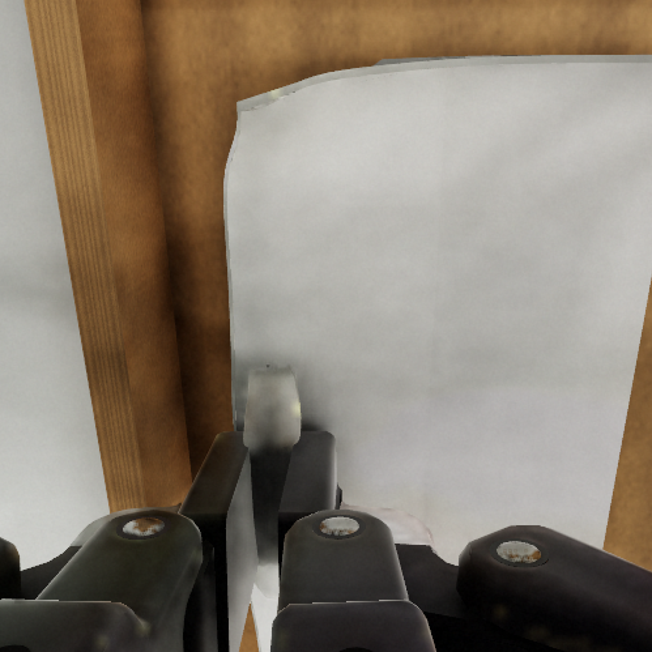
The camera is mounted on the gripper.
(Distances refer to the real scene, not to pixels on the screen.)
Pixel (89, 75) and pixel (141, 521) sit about 0.06 meters from each other.
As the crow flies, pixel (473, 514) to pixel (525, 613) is 0.06 meters.
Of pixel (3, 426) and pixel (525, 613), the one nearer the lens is pixel (525, 613).
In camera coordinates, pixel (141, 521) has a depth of 0.08 meters.
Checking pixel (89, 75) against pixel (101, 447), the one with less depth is pixel (89, 75).
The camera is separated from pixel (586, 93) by 0.10 meters.
